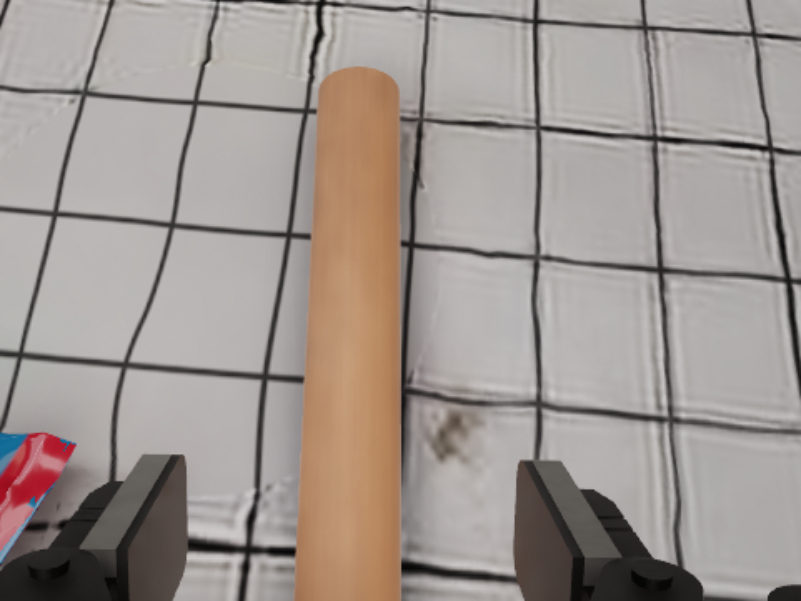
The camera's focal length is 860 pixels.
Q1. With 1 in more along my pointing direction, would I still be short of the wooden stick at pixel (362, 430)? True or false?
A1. True

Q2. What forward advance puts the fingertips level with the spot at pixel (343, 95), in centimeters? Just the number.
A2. 12.6

